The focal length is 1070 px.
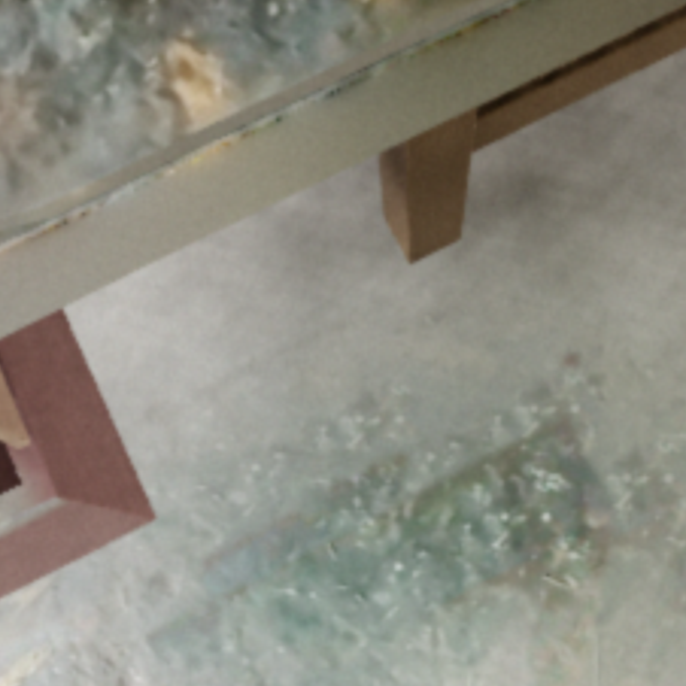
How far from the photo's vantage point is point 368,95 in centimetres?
38.2

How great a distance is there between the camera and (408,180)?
1.009 metres

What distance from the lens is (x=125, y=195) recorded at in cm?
36.5

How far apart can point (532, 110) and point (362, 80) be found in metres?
0.719

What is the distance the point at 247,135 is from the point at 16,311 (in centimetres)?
11.8

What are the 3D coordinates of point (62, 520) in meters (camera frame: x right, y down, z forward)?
(-0.200, 0.127, 0.766)

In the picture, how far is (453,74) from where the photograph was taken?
399 mm

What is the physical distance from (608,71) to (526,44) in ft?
2.264

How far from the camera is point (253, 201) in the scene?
42.1 centimetres

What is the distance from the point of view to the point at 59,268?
394 mm

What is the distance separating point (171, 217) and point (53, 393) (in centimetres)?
45.1

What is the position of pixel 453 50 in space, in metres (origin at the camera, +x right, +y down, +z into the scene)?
(0.039, -0.104, 0.380)

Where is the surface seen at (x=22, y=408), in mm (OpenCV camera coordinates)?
(-213, 43, 716)

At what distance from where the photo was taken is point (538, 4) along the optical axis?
0.378m

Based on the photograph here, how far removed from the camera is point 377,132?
0.415m

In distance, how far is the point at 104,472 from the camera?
0.849 m
